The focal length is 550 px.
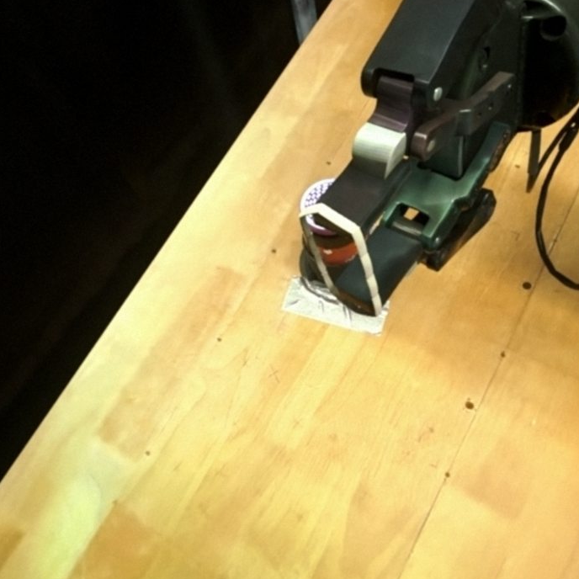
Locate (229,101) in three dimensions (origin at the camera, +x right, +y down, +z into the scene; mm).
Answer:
(-138, -426, 1229)

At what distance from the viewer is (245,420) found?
64.0 cm

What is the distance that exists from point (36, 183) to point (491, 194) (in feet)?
2.349

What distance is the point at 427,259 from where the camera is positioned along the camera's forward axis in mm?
262

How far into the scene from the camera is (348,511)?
0.584m

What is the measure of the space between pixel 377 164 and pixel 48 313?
924 mm

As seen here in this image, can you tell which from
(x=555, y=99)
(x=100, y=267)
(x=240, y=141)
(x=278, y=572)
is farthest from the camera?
(x=100, y=267)

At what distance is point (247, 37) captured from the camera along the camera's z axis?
3.822ft

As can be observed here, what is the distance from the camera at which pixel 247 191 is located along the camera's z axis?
774mm

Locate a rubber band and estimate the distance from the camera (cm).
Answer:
(354, 234), 18.9 cm

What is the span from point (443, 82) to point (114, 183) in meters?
0.818

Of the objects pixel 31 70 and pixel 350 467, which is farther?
pixel 31 70

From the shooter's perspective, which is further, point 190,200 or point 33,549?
point 190,200

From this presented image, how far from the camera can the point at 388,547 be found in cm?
56.5

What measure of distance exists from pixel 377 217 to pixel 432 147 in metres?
0.035

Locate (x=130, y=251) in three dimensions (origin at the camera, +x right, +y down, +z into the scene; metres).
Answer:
(-0.316, -0.076, 1.063)

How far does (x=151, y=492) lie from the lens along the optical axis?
0.622 metres

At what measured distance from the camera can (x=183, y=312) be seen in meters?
0.711
